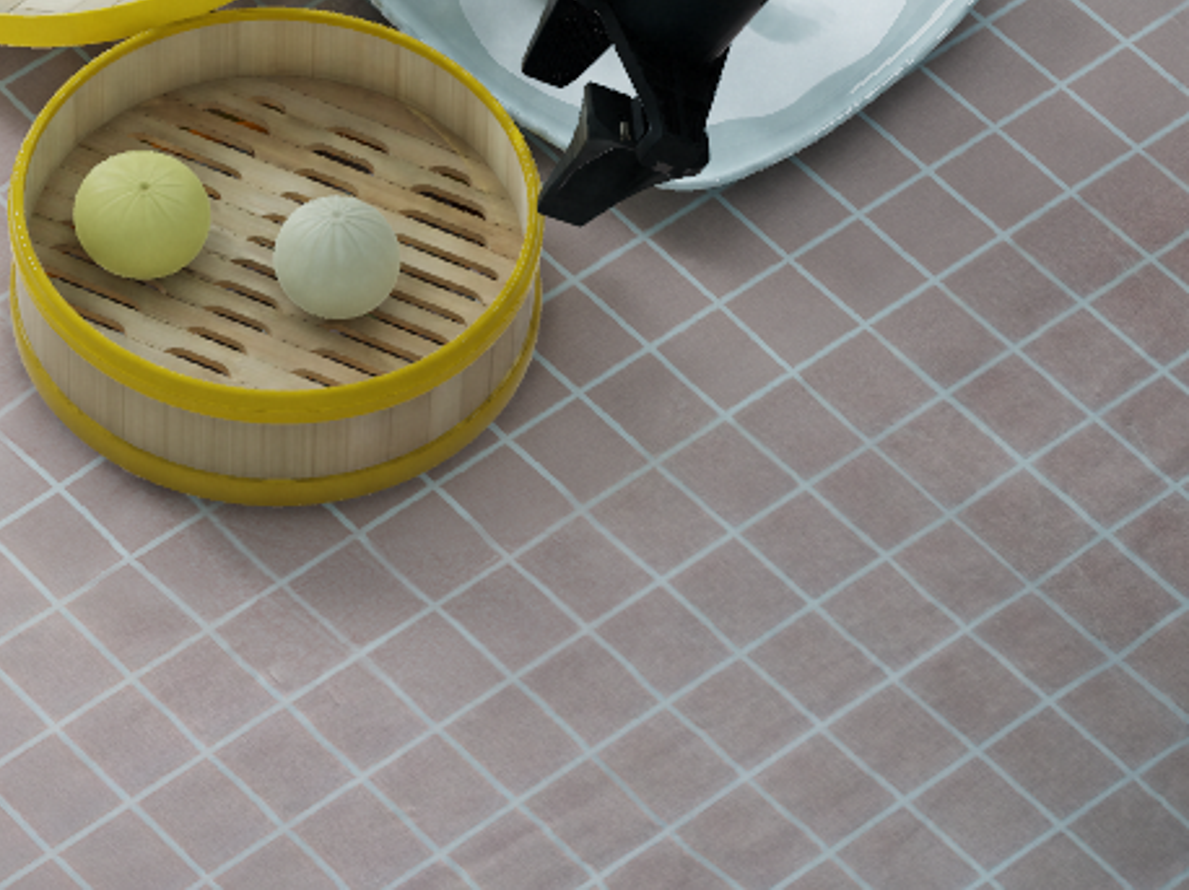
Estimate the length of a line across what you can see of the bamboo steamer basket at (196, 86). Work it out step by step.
True size: about 21.5 cm
Opposite edges: (13, 256), (539, 256)
Size in pixels = 539 - 13 = 526 px
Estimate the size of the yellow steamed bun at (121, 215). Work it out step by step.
True size: about 5.7 cm
Opposite edges: (72, 215), (210, 215)
Size in pixels = 210 - 72 = 138 px
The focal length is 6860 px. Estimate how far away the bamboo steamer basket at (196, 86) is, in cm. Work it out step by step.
Distance from the camera = focal length * true size / size in pixels = 6860 * 21.5 / 526 = 280.4 cm
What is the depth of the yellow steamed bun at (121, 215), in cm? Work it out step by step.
Distance from the camera = focal length * true size / size in pixels = 6860 * 5.7 / 138 = 283.3 cm
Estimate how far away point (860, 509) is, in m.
2.801
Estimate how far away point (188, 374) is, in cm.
281.3
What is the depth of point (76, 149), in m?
2.894
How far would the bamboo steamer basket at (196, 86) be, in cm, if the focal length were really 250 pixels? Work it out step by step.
Distance from the camera = focal length * true size / size in pixels = 250 * 21.5 / 526 = 10.2 cm
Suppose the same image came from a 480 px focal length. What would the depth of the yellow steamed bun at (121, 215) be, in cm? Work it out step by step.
Distance from the camera = focal length * true size / size in pixels = 480 * 5.7 / 138 = 19.8 cm
